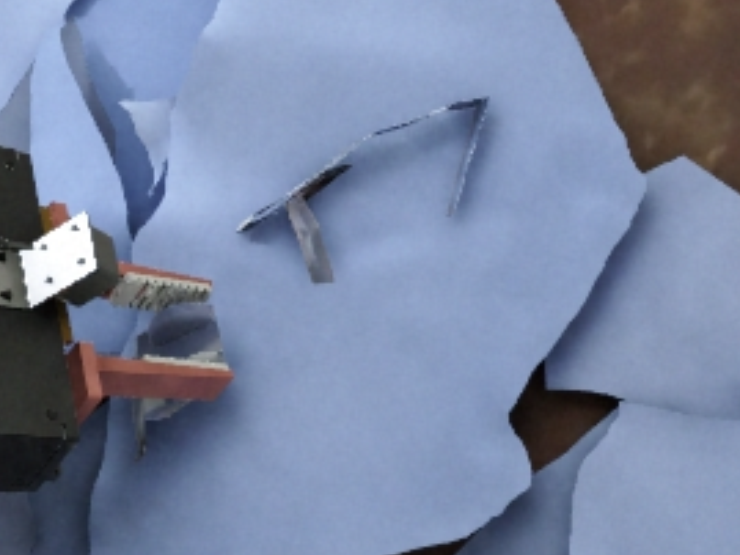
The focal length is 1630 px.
**depth of pixel x=546, y=53
(A) 53 centimeters
(B) 248 centimeters
(C) 88 centimeters
(D) 148 centimeters**
C

**Please give distance of pixel x=645, y=353 from pixel x=199, y=548.
(A) 23 centimeters
(B) 13 centimeters
(C) 7 centimeters**
A

**So how far away from us is pixel x=103, y=408 in this picture?
(A) 80 centimeters
(B) 54 centimeters
(C) 25 centimeters
(D) 37 centimeters**
A

**Need depth of pixel x=199, y=548 from the camera.
(A) 70 centimeters
(B) 39 centimeters**
A

**How far apart are pixel x=416, y=204 and pixel x=103, y=408 in real space, point to point?
(A) 38 centimeters
(B) 19 centimeters**
B

